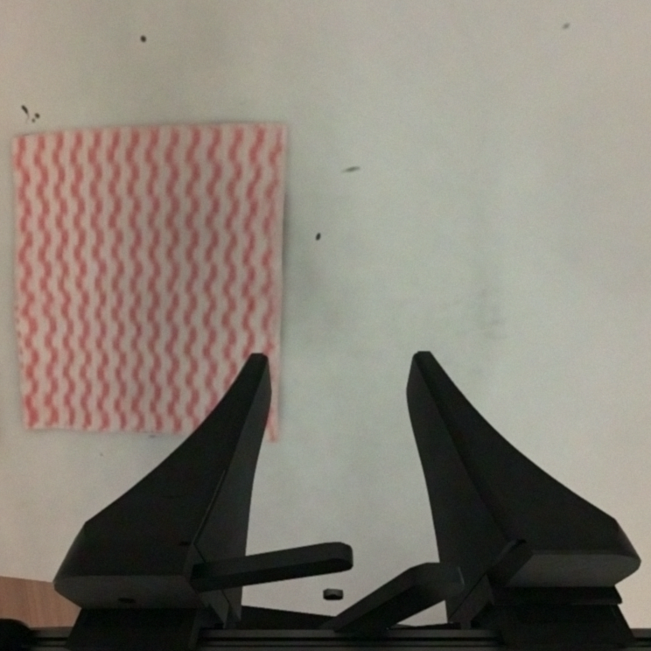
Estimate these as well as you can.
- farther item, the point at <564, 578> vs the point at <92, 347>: The point at <92, 347>
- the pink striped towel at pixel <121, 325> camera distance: 10.7 inches
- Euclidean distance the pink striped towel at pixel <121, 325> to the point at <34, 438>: 5.2 inches
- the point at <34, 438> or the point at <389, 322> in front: The point at <389, 322>
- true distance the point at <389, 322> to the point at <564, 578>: 7.3 inches
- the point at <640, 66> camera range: 8.2 inches
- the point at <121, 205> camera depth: 10.5 inches
